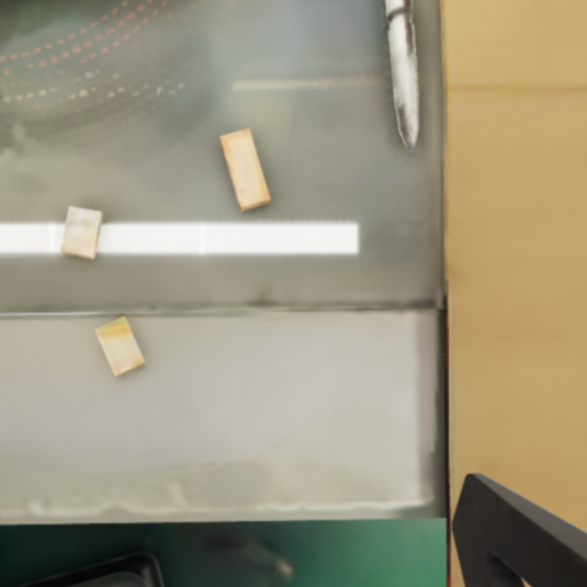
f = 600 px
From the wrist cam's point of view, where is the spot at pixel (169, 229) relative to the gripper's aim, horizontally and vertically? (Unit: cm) left: 2.2 cm / up: 0.9 cm
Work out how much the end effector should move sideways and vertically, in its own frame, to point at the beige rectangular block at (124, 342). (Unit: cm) left: 3.8 cm / down: 2.6 cm
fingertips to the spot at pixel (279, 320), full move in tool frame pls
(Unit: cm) right: 2.0 cm / down: 2.0 cm / forward: 11.9 cm
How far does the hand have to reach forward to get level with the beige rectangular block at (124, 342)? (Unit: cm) 11.1 cm
